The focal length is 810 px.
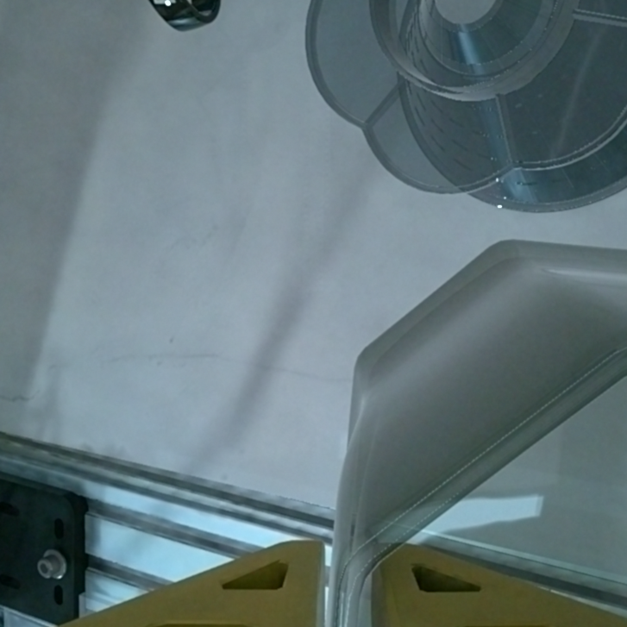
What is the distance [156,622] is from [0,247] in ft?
1.226

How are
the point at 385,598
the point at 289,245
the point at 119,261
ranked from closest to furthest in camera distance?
the point at 385,598 → the point at 289,245 → the point at 119,261

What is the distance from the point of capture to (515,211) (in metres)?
0.280

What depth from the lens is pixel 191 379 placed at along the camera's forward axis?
0.359m

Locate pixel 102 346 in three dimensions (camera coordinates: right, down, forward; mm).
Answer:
(-100, 16, 383)

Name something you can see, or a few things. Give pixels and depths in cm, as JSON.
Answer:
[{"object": "grey clear dripper", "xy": [537, 103], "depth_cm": 20.1}]

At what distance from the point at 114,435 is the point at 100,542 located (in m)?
0.058

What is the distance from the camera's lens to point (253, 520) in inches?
13.92

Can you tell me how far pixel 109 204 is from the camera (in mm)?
371

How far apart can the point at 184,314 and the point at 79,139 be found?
96 millimetres

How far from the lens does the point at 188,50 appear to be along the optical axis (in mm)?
341

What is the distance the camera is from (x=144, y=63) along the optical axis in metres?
0.353

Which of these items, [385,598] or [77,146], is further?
[77,146]

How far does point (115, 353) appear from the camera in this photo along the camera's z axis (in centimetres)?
37.9

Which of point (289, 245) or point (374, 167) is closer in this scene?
point (374, 167)

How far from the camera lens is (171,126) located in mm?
349

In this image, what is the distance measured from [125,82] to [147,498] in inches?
7.46

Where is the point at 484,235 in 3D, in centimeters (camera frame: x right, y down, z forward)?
(6.1, -2.8, 28.7)
